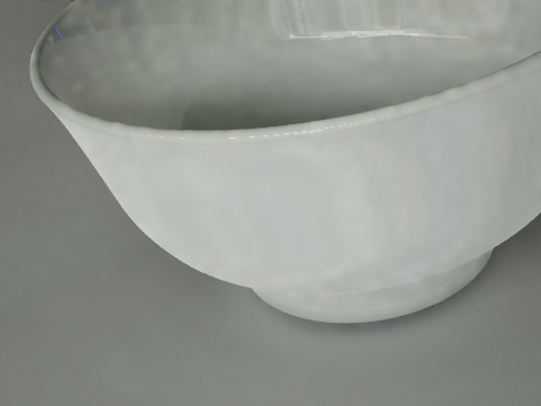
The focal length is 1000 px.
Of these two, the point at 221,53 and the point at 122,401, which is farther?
the point at 221,53

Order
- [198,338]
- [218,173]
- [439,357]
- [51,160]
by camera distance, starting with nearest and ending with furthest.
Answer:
[218,173], [439,357], [198,338], [51,160]

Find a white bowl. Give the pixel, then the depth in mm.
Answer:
(418, 27), 261 mm

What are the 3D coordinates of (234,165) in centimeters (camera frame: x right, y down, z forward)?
(-0.6, -0.6, 16.4)

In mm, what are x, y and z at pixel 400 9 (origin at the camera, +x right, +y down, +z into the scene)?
(34, -51, 262)

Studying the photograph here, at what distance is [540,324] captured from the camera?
0.676ft

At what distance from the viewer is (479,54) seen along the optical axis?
251 mm

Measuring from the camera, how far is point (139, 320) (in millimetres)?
234

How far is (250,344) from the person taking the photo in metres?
0.218

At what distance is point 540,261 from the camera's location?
22.4 centimetres

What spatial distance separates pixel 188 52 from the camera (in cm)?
25.6

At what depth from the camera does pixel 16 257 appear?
26.9 centimetres

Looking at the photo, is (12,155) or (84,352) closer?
(84,352)

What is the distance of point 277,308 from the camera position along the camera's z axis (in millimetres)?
227

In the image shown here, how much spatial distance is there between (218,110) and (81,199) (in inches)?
2.24

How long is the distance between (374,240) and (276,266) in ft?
0.064

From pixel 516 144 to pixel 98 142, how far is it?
7.3 cm

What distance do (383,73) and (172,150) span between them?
113mm
